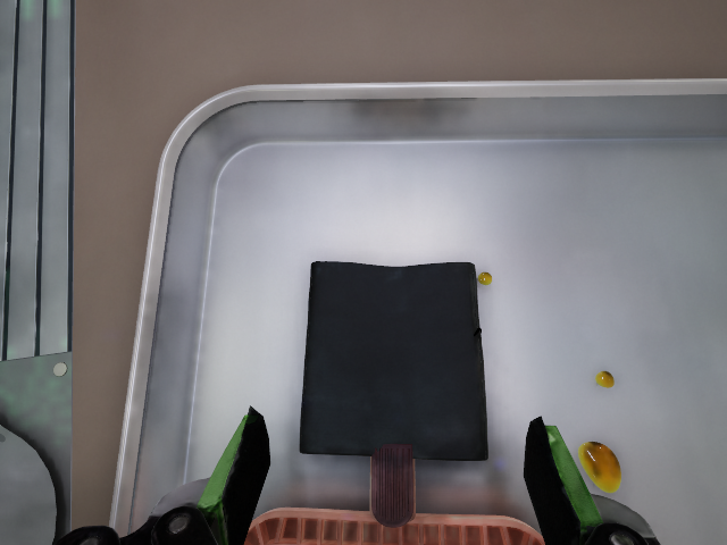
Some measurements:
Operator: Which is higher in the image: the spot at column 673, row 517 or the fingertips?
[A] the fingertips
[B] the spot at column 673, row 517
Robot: A
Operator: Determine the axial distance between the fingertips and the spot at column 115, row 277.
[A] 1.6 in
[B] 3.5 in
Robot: B
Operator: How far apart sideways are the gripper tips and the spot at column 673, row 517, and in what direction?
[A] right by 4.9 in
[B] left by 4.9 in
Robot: A
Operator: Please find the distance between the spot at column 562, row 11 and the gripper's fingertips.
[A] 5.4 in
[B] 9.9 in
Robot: B
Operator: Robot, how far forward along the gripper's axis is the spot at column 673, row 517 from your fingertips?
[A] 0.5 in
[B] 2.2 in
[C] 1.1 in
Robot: C
